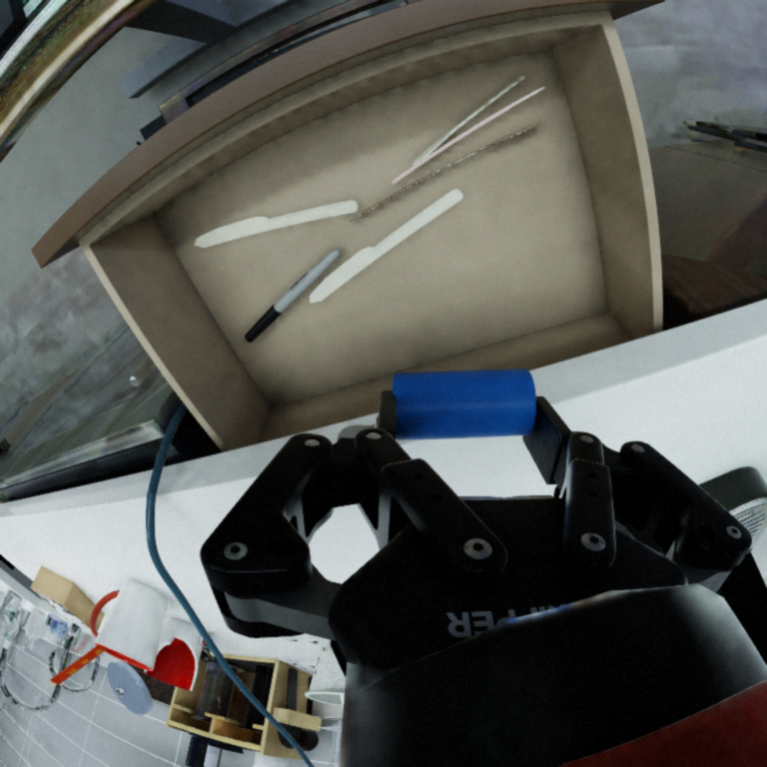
**Question:** Exercise: find the lateral displacement from the fingertips to the power cord at x=156, y=472. (Unit: centimetres) No need to be exact. Use signs: + is right.
**Answer:** -23

**Question:** Would a 8 cm advance of the TCP along its approach vector fall short of the cream plastic knife at x=454, y=195?
**Answer:** yep

**Question:** What left-right and up-down translation of the end effector aligns it with the grey pen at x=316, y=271, leaving depth alone in centimetres? No need to be exact. Use signs: + is right and up.
**Answer:** (-10, +4)

**Question:** Lateral offset direction of the cream plastic knife at x=454, y=195 relative to the TCP: left or right?
**Answer:** right

**Question:** How much distance separates the camera from the power cord at x=156, y=472 in centimetres? No need to be exact.
**Answer:** 29

**Question:** how much further forward from fingertips to the grey pen
(Unit: centimetres) No need to be exact.
**Answer:** 20

